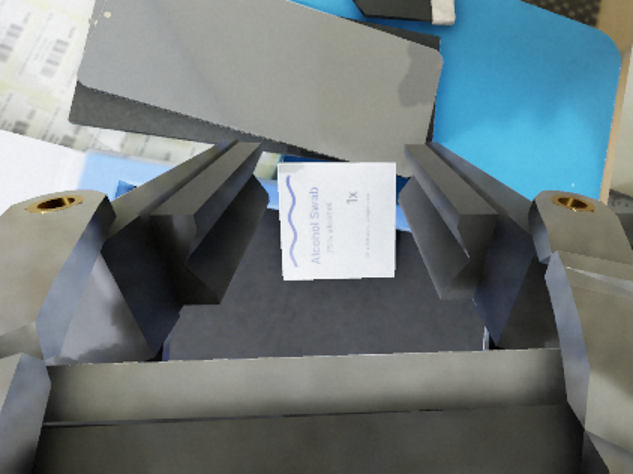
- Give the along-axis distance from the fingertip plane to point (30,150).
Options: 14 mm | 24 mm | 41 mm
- 24 mm
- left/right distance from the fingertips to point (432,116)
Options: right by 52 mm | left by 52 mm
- right by 52 mm
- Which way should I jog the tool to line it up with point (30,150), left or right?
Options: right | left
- left
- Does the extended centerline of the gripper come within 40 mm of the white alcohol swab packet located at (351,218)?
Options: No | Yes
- Yes
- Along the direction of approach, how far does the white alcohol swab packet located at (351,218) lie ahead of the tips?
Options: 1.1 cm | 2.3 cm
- 1.1 cm
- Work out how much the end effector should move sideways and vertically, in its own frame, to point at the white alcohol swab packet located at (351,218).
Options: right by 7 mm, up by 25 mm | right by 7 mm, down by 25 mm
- right by 7 mm, down by 25 mm
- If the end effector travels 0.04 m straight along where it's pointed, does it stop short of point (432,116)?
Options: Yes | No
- Yes
